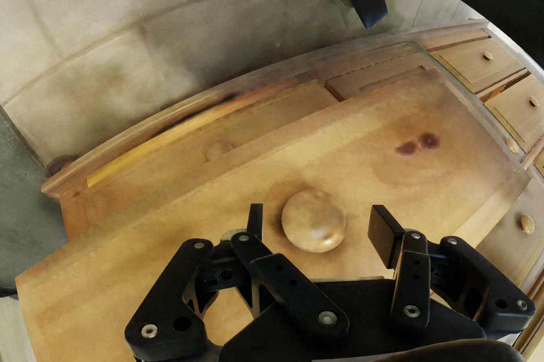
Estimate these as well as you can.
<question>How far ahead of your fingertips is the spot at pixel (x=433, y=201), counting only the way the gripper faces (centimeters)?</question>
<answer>4.5</answer>
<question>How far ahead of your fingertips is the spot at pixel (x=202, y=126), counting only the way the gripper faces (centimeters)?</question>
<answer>37.5</answer>
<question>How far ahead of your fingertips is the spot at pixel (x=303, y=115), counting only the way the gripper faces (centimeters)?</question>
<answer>38.6</answer>
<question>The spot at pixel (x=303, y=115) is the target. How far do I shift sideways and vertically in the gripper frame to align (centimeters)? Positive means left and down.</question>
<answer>(-3.2, -2.4)</answer>
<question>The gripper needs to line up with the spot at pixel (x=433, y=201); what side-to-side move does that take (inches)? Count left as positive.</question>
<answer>-4.3</answer>
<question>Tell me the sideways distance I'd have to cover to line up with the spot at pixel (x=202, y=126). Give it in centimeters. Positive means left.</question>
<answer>15.9</answer>
